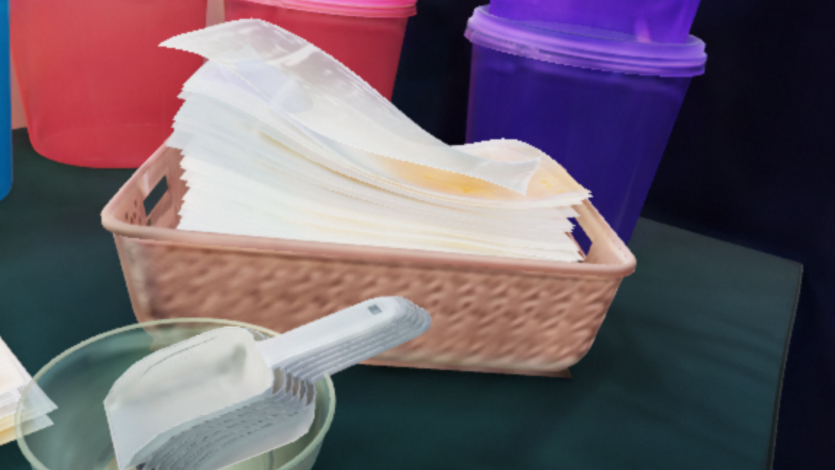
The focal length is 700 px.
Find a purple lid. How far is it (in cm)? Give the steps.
Location: (690, 54)
Edge pixels: (468, 19), (707, 55)
Size in pixels = √((707 - 468)² + (55 - 19)²) = 242 px
Actual size ≈ 20.1 cm
Distance from the camera = focal length · actual size / size in pixels = 700 · 20.1 / 242 = 58.1 cm
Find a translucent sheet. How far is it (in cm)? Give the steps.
Location: (329, 90)
Edge pixels: (198, 30), (525, 191)
Size in pixels = √((525 - 198)² + (191 - 30)²) = 364 px
Actual size ≈ 23.2 cm
Distance from the camera = focal length · actual size / size in pixels = 700 · 23.2 / 364 = 44.6 cm
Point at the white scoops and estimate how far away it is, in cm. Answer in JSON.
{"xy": [239, 446], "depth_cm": 29.0}
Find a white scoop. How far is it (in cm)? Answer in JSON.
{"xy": [210, 369], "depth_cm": 32.3}
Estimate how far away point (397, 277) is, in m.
0.401
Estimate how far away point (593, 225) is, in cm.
47.8
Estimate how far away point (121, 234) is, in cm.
37.6
